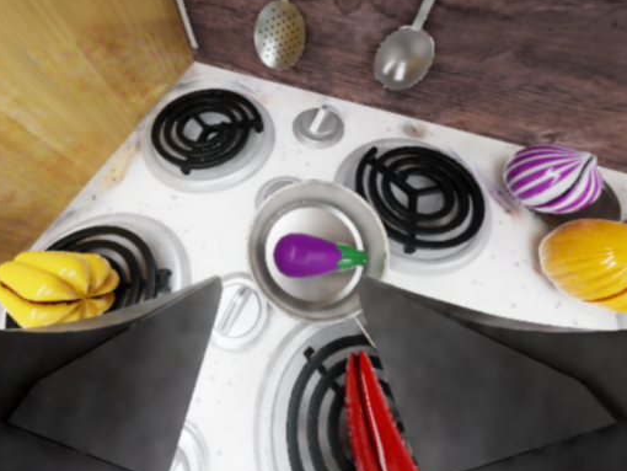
[request] Tell me the actual length of the purple eggplant seen at 317,255. Use meters. Just the number.
[reply] 0.070
[request] What gripper opening do I need for the purple eggplant seen at 317,255 (meters)? Just the number.
[reply] 0.026
